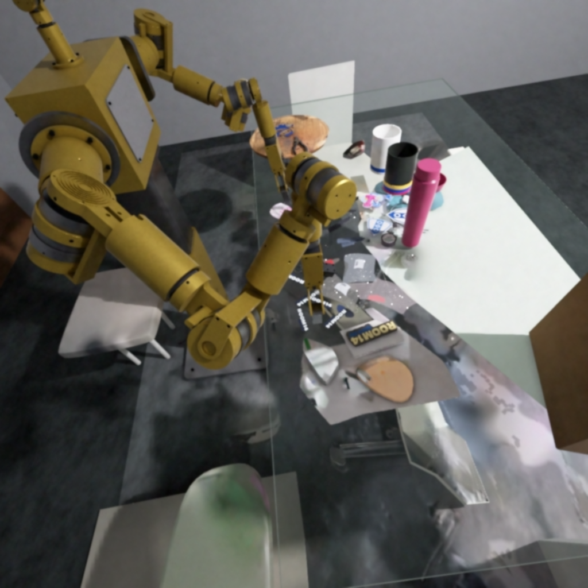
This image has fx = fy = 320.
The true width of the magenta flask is 0.07 metres.
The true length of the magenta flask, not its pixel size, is 0.28 metres.
